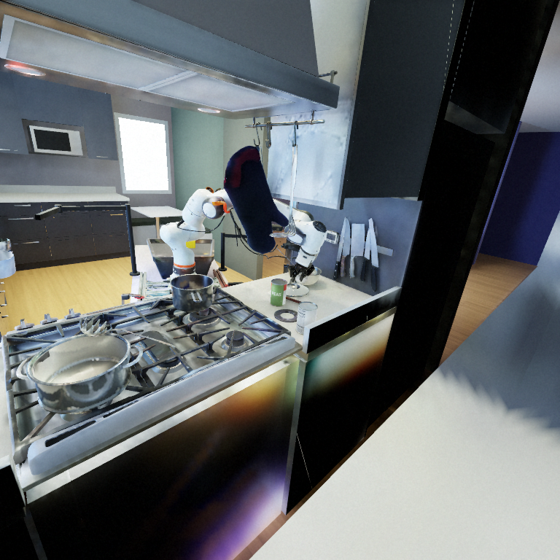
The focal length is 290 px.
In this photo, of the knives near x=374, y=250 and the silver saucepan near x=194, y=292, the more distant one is the knives.
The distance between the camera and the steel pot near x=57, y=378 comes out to 75 centimetres.
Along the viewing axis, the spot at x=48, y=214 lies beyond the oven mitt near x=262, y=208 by 36 centimetres.
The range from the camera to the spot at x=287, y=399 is 109 centimetres.
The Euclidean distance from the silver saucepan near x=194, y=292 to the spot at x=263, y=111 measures 66 centimetres.
